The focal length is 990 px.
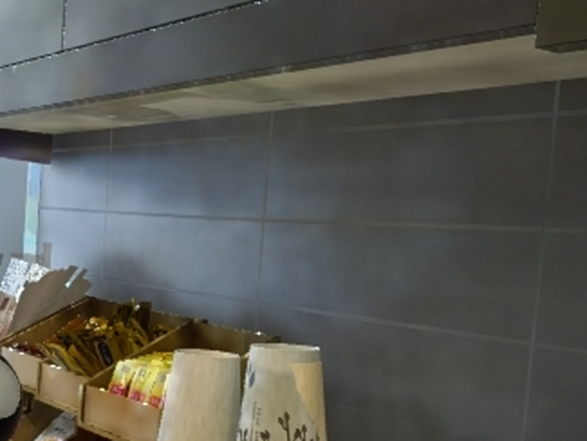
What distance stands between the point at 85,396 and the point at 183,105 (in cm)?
38.3

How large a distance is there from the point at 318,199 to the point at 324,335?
0.515ft

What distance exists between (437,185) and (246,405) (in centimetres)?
33.4

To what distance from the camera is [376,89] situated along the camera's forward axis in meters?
1.046

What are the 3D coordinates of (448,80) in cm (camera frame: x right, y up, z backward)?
(14.1, 12.8, -97.2)

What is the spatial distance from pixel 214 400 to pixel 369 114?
0.405 m

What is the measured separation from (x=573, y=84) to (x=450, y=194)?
0.159 metres

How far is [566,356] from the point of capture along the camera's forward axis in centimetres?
91.3

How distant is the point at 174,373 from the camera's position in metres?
0.876

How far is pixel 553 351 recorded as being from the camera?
0.923 meters

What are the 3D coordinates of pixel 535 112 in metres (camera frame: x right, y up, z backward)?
(0.216, 0.096, -0.960)

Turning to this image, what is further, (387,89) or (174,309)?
(174,309)

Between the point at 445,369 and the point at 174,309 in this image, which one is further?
the point at 174,309

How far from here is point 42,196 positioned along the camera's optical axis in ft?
5.693

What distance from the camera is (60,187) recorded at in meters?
1.683

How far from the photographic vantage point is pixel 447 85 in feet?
3.292

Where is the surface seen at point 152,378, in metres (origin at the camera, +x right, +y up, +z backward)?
(-0.155, -0.175, -1.085)

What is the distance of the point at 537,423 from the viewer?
92.8 cm

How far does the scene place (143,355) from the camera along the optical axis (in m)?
1.164

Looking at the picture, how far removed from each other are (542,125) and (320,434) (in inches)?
13.78
